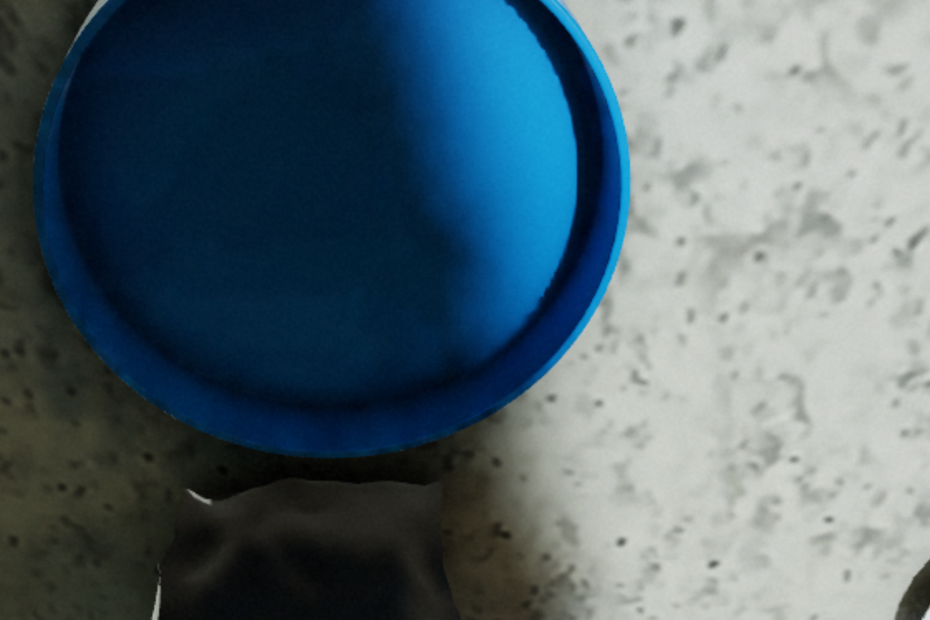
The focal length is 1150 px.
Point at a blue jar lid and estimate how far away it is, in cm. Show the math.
Position in the image: (184, 201)
Edges: (33, 203), (629, 203)
Size in the image = 629 - 33 = 596 px
Physical size ≈ 9.8 cm
Distance = focal length * physical size / size in the image = 1150 * 9.8 / 596 = 18.9 cm
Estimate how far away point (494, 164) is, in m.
0.195
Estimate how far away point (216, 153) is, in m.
0.193
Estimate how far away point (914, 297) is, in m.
0.216
